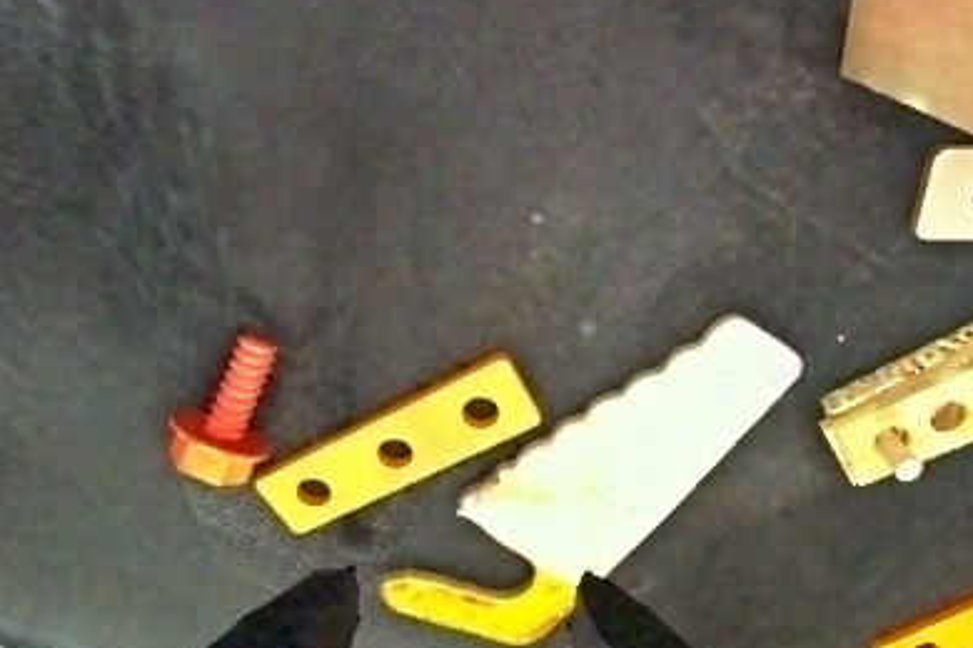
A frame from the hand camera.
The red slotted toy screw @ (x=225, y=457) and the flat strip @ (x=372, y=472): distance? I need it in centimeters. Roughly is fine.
6cm
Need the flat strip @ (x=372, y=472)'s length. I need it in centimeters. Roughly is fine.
11cm
